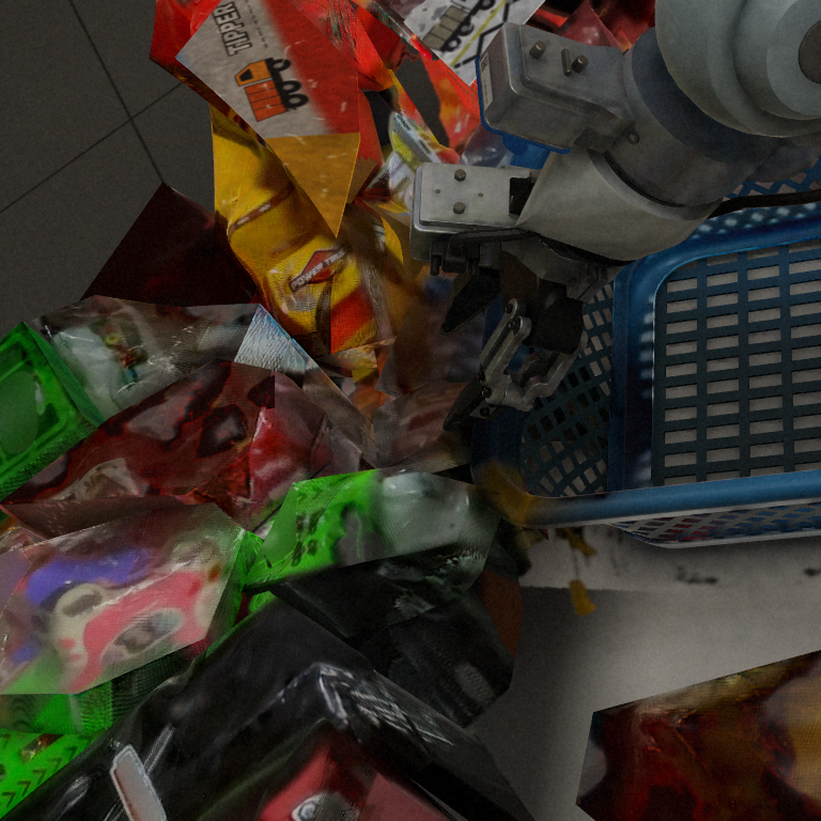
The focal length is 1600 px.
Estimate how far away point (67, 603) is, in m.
0.876
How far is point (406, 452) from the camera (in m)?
0.902
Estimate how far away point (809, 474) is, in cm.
80.4
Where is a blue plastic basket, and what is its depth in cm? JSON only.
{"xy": [626, 504], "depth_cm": 83.9}
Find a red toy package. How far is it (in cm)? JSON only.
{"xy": [266, 52], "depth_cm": 88.4}
